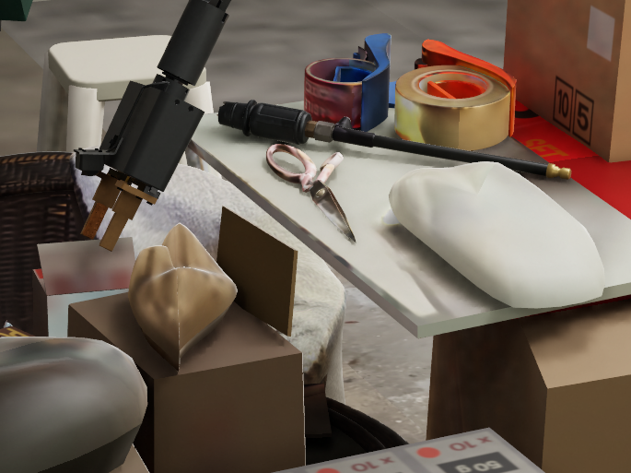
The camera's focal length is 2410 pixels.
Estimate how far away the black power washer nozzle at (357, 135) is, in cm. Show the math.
True size ≈ 38.3 cm
Opposite edges: (218, 112), (571, 171)
Size in pixels = √((571 - 218)² + (171 - 112)²) = 358 px
Distance = focal length · true size / size in pixels = 2410 · 38.3 / 358 = 257.8 cm
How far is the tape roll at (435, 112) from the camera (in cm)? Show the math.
True size ≈ 13.0 cm
Opposite edges: (395, 85), (514, 106)
Size in pixels = √((514 - 395)² + (106 - 85)²) = 121 px
Distance = focal length · true size / size in pixels = 2410 · 13.0 / 121 = 258.9 cm
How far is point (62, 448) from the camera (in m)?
1.881
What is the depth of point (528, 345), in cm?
222.0
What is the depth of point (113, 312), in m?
2.188
